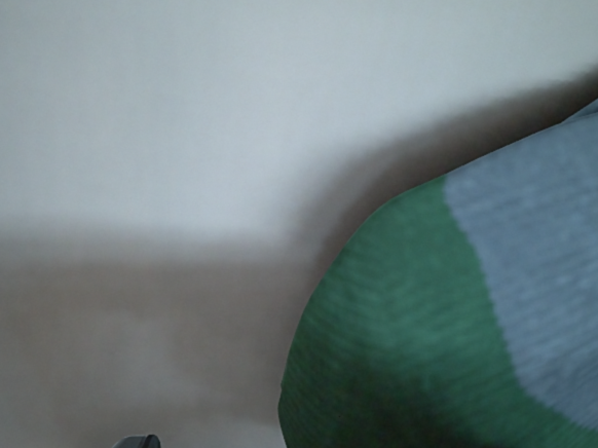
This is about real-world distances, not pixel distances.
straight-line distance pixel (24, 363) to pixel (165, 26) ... 2.7 in.
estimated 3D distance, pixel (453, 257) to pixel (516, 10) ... 1.0 in.
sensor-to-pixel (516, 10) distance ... 3.6 in.
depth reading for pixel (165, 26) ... 3.7 in.
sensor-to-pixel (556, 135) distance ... 3.6 in.
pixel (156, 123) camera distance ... 4.1 in.
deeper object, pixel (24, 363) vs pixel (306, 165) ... Pixel (24, 363).
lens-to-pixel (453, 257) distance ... 3.7 in.
